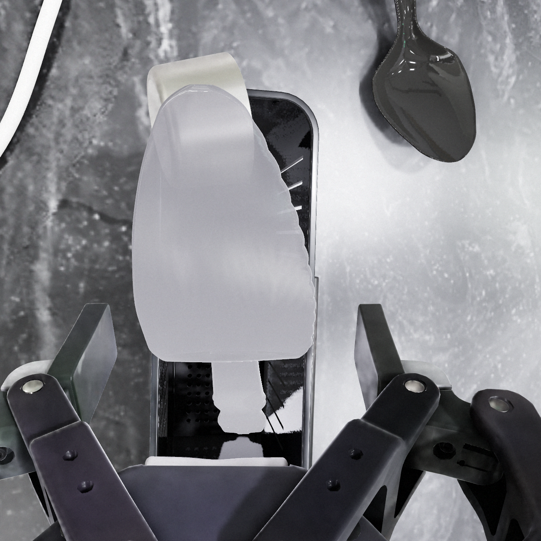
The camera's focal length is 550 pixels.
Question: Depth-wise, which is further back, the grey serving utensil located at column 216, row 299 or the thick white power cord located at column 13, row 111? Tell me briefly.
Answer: Farther: the thick white power cord

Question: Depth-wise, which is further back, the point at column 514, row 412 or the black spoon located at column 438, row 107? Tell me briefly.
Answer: Farther: the black spoon located at column 438, row 107

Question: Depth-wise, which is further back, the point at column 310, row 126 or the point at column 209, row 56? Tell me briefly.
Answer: Farther: the point at column 310, row 126

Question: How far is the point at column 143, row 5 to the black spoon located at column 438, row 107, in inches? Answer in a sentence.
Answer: It's about 6.9 in.

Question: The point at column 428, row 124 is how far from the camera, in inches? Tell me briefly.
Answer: About 12.5 in from the camera.

